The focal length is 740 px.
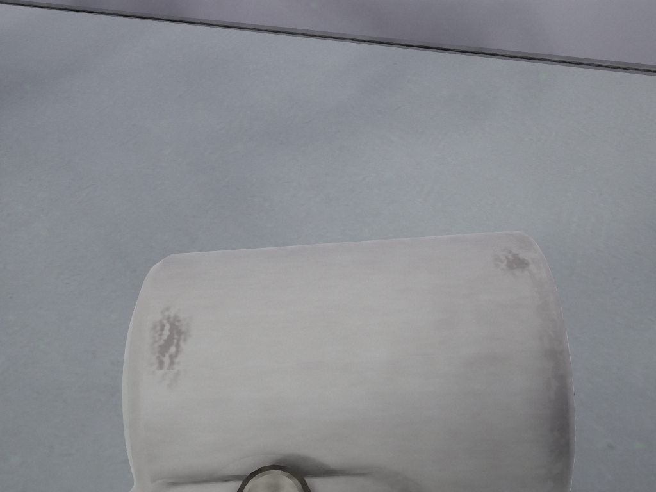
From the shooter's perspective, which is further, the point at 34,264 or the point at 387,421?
the point at 34,264

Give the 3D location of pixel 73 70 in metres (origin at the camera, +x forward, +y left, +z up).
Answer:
(0.522, 0.179, 0.124)

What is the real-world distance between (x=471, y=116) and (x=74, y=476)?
0.940 feet

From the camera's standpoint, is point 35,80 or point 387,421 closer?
point 387,421

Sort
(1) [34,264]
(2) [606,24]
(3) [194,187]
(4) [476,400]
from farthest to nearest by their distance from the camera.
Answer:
(2) [606,24]
(3) [194,187]
(1) [34,264]
(4) [476,400]

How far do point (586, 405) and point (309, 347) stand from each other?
7.65 inches

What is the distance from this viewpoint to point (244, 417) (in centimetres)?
7.3

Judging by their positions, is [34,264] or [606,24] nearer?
[34,264]

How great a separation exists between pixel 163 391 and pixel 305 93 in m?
0.402

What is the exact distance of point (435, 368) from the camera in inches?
2.88

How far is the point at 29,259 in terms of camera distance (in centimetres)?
33.5

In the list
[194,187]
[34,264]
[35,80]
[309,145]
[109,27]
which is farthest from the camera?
[109,27]

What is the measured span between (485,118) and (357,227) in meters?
0.126

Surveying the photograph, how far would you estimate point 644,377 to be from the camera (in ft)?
0.825

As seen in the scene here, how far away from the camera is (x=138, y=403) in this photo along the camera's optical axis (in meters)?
0.074

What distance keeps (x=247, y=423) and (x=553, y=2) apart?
46.4cm

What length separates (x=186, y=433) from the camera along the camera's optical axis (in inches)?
2.90

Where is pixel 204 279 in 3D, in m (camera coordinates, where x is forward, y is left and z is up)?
(0.081, 0.013, -0.004)

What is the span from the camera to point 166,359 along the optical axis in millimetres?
75

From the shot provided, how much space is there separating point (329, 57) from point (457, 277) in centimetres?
44.9

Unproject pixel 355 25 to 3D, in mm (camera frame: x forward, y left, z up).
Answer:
(548, -20, 163)

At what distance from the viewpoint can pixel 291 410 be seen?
0.073 metres

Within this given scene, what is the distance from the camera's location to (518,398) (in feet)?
0.238
